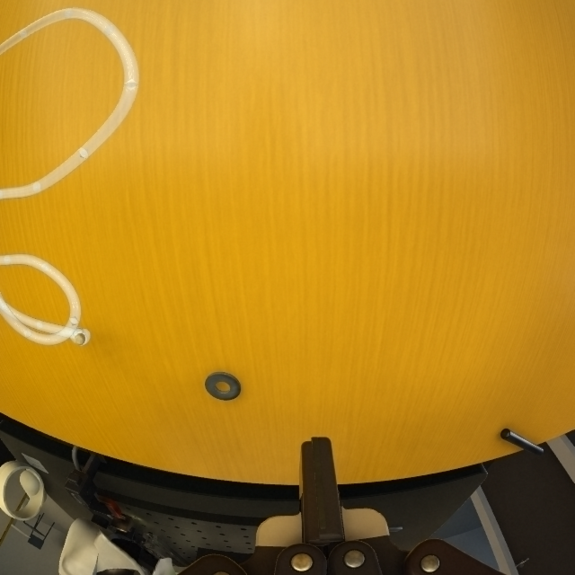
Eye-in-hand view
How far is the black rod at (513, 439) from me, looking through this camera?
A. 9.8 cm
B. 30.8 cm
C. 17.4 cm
C
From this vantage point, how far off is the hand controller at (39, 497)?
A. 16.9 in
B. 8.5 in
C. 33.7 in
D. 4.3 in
B
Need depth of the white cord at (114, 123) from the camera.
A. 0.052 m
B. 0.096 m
B
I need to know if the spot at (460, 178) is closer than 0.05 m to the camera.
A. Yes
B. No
B
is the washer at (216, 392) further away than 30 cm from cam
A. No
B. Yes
A
